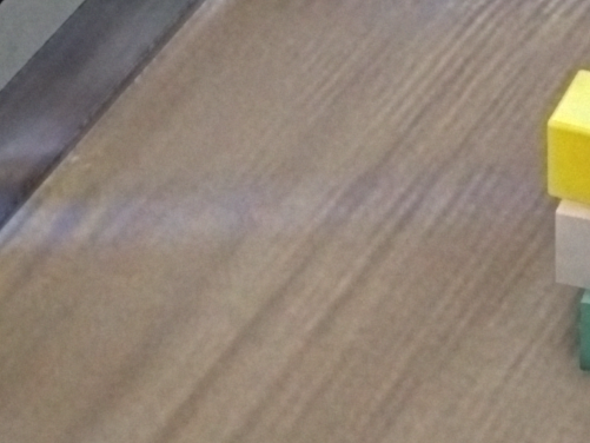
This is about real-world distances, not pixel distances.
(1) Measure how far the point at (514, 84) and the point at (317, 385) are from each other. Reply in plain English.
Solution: Best guess: 0.16 metres.
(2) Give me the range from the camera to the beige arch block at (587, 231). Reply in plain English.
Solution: 1.20 metres from the camera.
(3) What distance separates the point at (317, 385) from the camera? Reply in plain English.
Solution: Looks like 1.23 metres.
